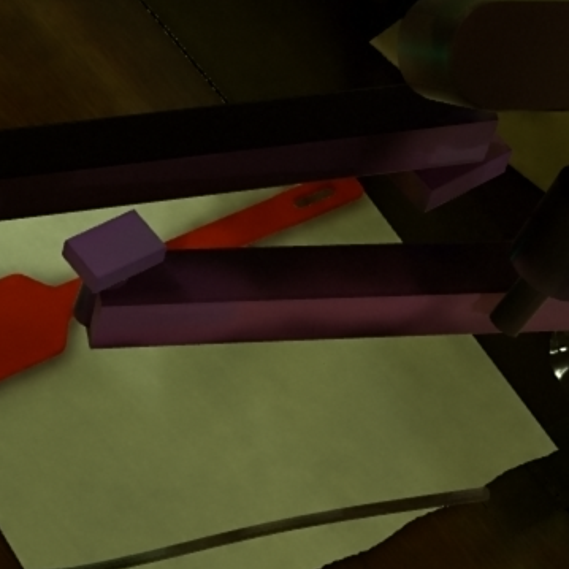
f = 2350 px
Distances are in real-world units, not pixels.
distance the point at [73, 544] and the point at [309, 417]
Just about 14.0 cm.
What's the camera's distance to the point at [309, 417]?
The point at [309, 417] sits about 118.6 cm away.
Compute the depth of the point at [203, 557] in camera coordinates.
The depth is 113.3 cm.
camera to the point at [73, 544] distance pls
Roughly 112.7 cm from the viewpoint.
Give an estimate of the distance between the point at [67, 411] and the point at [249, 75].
24.7 cm
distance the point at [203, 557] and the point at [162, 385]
About 9.8 cm.
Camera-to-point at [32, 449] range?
About 115.4 cm from the camera.
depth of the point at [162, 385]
Roughly 118.5 cm.
